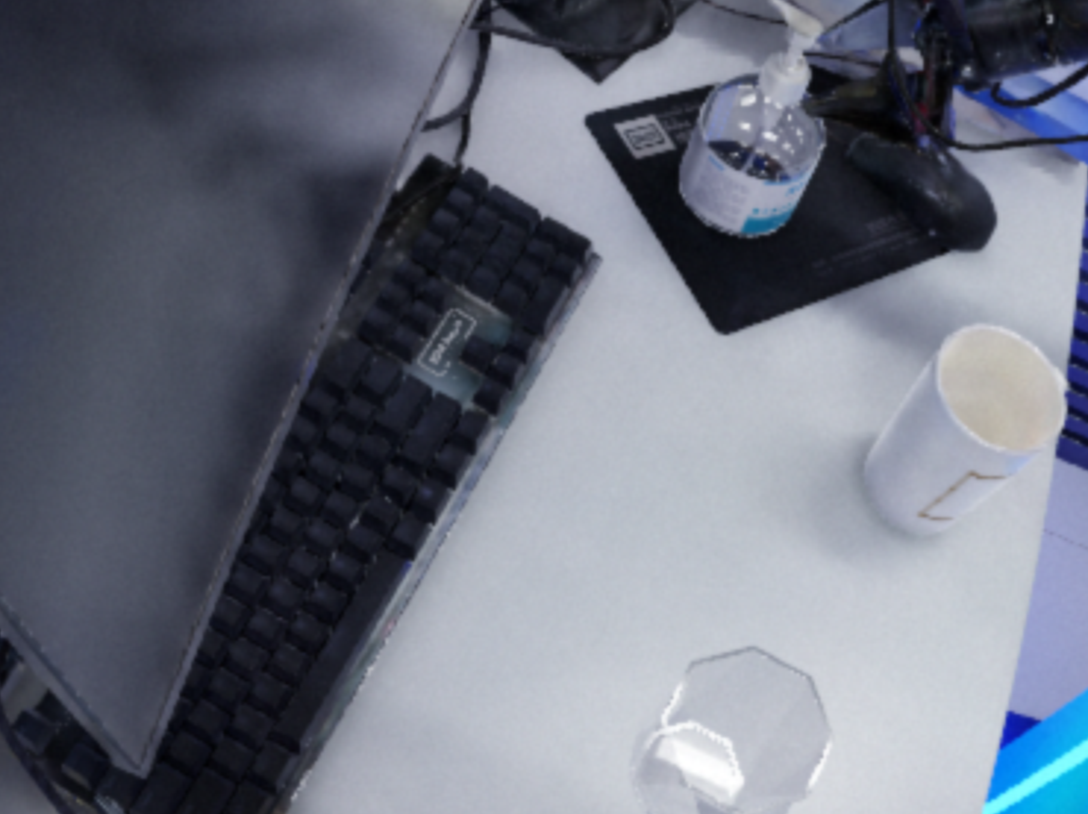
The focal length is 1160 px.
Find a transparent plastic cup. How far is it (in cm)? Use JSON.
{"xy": [692, 756], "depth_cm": 56.6}
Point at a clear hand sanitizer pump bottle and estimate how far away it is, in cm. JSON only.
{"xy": [724, 189], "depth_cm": 76.0}
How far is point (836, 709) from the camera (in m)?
0.60
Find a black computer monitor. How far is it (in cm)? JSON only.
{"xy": [201, 13], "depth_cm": 27.6}
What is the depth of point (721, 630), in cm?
62.0
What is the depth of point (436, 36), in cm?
60.2
